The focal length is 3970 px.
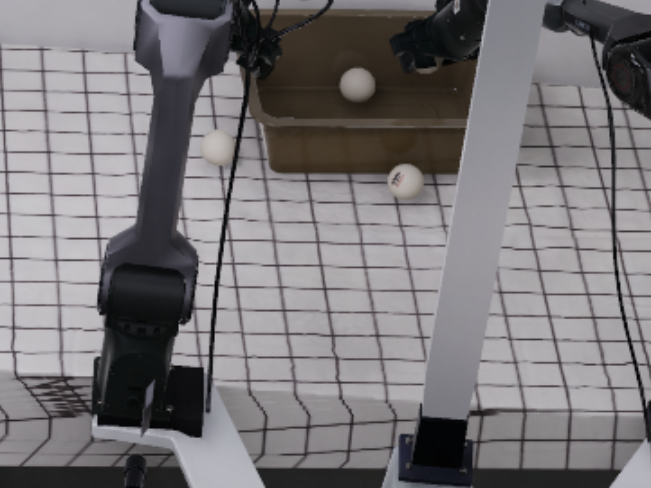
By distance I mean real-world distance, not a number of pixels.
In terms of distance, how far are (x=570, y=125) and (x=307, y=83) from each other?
30.6 centimetres

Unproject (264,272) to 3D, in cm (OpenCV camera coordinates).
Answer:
(-6.6, 3.1, 427.0)

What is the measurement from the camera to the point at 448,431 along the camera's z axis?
395.7 centimetres

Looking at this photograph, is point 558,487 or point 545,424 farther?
point 558,487

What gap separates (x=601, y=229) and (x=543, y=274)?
0.116m

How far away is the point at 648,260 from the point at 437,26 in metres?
0.350

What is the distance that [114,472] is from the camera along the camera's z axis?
4.956 meters

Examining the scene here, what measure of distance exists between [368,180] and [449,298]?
1.903 ft

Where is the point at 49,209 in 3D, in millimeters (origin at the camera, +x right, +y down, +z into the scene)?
(-301, -37, 4322)

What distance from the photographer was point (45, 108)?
4475mm

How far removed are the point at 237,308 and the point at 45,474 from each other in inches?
32.05

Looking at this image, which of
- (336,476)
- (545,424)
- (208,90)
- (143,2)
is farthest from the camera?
(336,476)

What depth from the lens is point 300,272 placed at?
4.277 metres

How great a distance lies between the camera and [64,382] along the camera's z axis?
4105mm

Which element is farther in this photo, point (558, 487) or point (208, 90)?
point (558, 487)

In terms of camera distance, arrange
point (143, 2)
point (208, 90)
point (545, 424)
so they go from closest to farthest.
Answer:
point (143, 2) < point (545, 424) < point (208, 90)

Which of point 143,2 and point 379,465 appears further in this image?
point 379,465

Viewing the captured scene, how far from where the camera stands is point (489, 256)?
3.834 meters

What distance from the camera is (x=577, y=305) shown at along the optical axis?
4282 mm

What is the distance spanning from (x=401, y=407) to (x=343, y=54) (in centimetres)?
57.2

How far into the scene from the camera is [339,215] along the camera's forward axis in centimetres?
437.0

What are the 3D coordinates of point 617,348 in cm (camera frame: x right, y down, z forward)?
(31.1, 11.1, 422.9)

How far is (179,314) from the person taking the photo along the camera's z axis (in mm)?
3945
